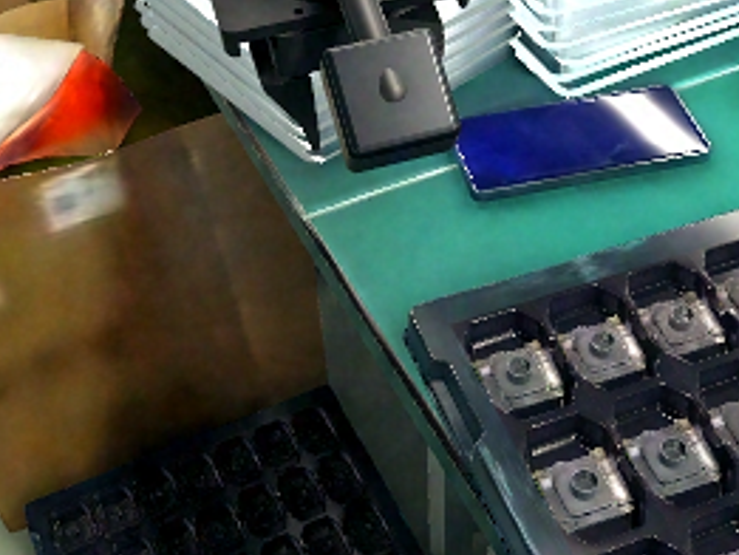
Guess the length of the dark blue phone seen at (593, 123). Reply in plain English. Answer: The real-world length of the dark blue phone seen at (593, 123) comes to approximately 0.174 m.
